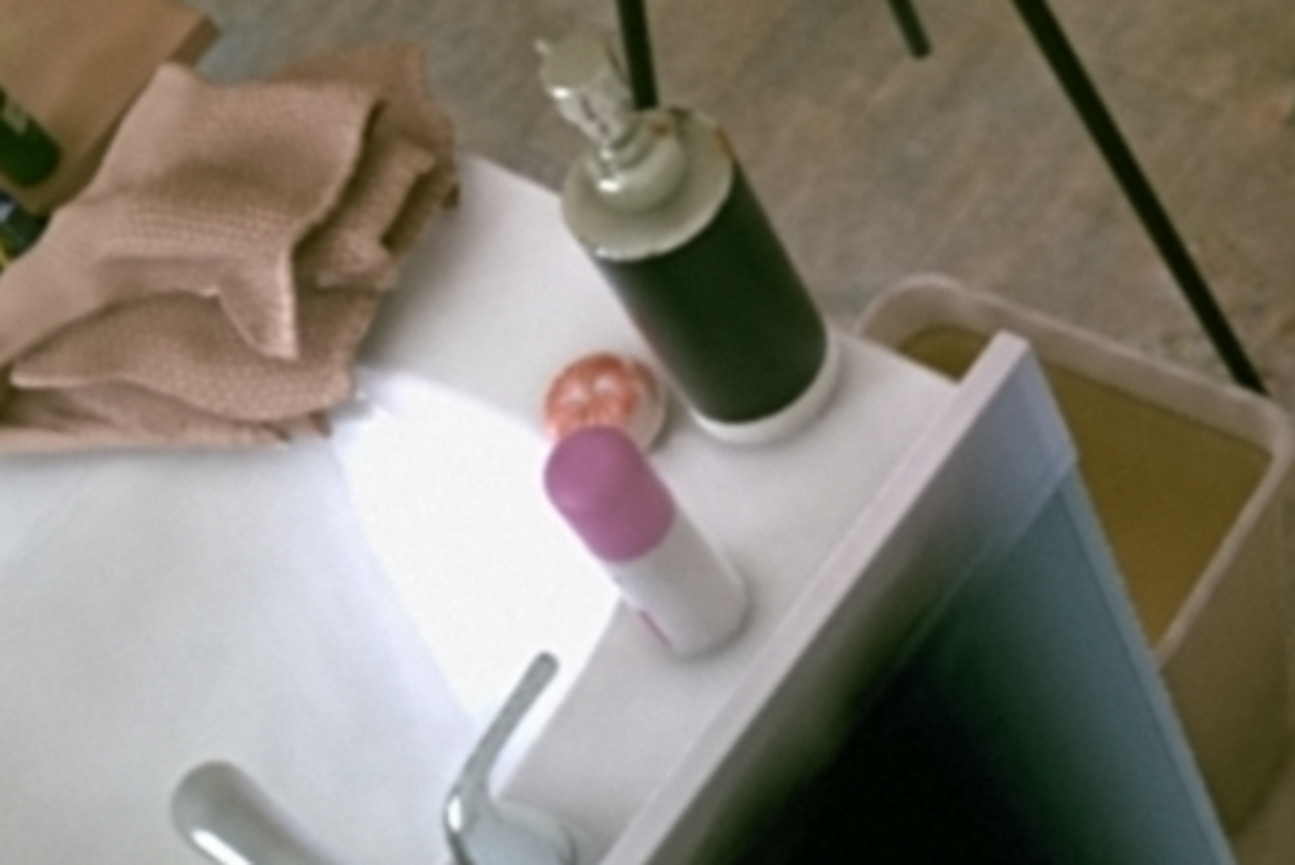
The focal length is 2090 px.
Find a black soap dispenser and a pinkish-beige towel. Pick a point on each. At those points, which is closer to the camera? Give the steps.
Black soap dispenser: at (712, 290), depth ~ 75.7 cm
Pinkish-beige towel: at (151, 293), depth ~ 94.5 cm
Comparison: 75.7 < 94.5
Answer: black soap dispenser
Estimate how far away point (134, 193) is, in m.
0.937
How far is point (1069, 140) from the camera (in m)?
2.008
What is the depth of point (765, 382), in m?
0.807
